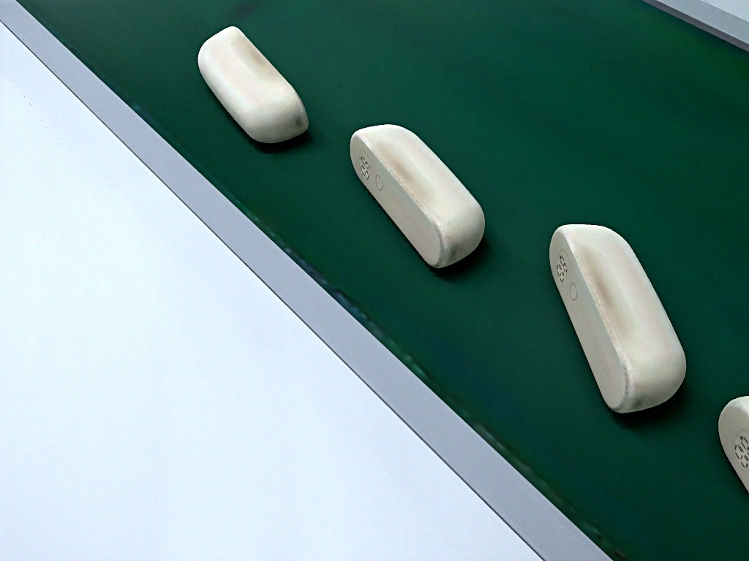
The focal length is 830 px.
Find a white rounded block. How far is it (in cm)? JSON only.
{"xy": [268, 94], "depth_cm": 52.0}
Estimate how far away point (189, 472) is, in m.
0.39
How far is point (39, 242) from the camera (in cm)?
49.5
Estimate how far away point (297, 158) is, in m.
0.53
